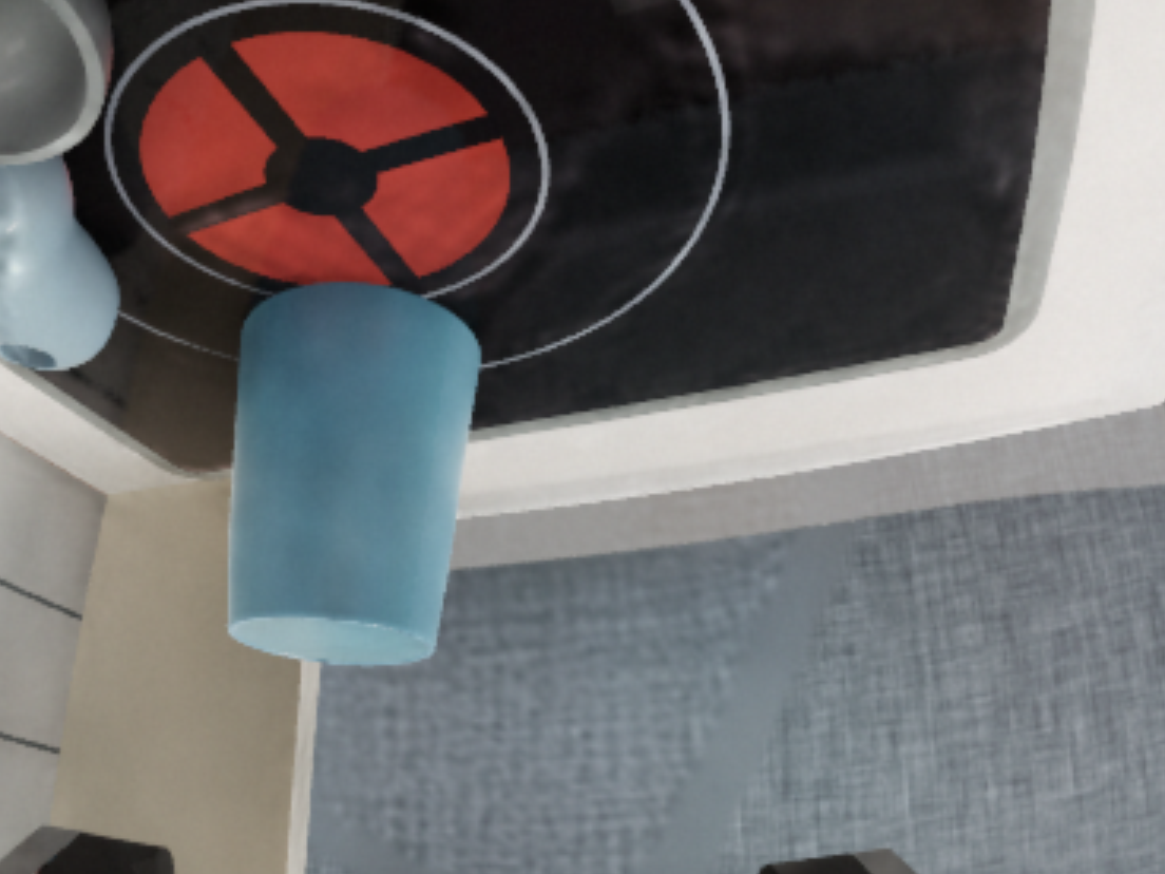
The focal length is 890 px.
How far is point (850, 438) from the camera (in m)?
0.19
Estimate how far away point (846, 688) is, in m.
0.24
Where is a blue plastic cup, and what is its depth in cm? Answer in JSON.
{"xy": [340, 387], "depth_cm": 13.0}
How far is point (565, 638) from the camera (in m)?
0.29
